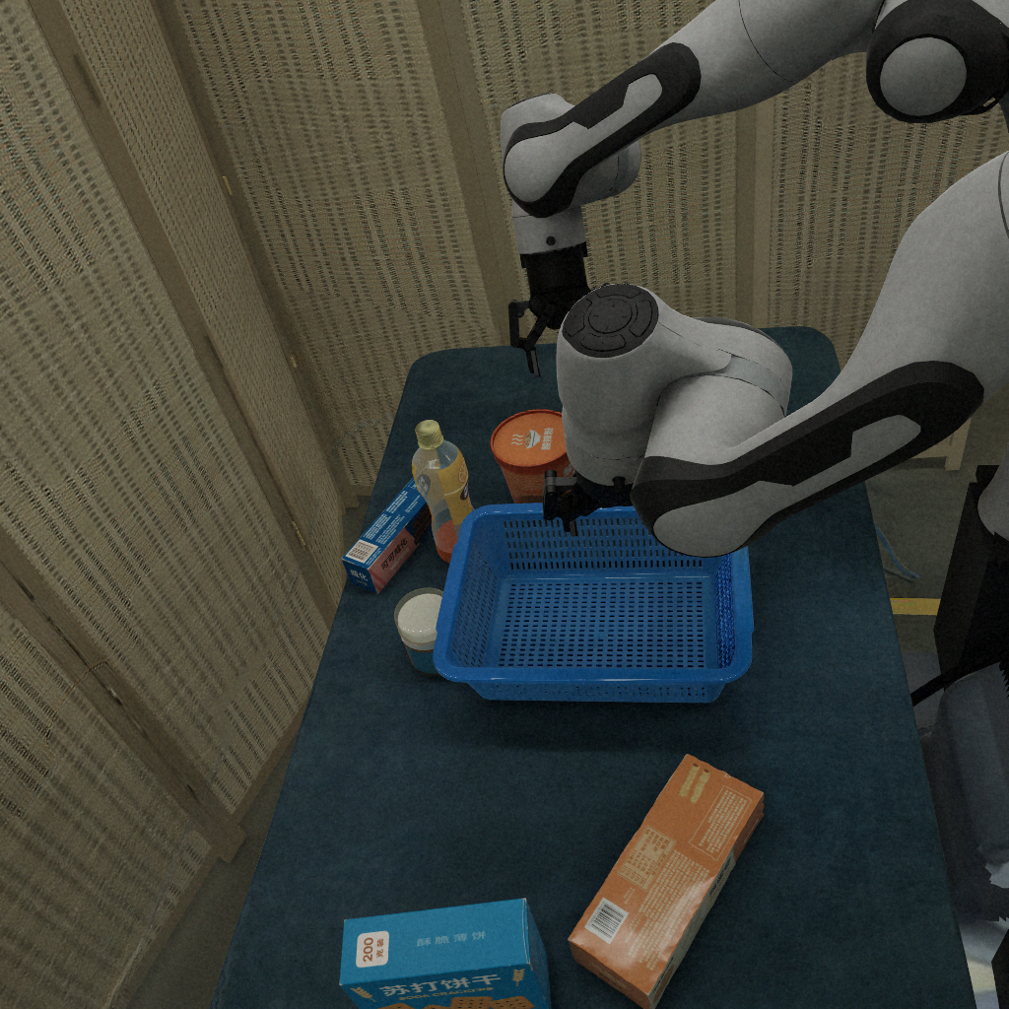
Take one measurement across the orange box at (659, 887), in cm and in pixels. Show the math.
True size ~ 23.2 cm
Edge pixels: (606, 982), (725, 771)
Apparent size = sqrt((725 - 606)**2 + (982 - 771)**2) = 242 px
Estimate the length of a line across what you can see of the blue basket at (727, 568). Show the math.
True size ~ 35.8 cm
Edge pixels: (441, 600), (752, 605)
Apparent size = sqrt((752 - 441)**2 + (605 - 600)**2) = 311 px
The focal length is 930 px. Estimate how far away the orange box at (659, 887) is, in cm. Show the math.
Depth = focal length * true size / apparent size = 930 * 23.2 / 242 = 89.2 cm
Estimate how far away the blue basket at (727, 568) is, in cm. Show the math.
Depth = focal length * true size / apparent size = 930 * 35.8 / 311 = 107.1 cm
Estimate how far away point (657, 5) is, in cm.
158.0
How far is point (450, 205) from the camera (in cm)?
182.3
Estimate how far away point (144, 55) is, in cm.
154.2
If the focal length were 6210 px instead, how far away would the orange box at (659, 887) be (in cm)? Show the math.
Depth = focal length * true size / apparent size = 6210 * 23.2 / 242 = 595.3 cm
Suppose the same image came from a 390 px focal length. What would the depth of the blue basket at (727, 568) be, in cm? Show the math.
Depth = focal length * true size / apparent size = 390 * 35.8 / 311 = 44.9 cm
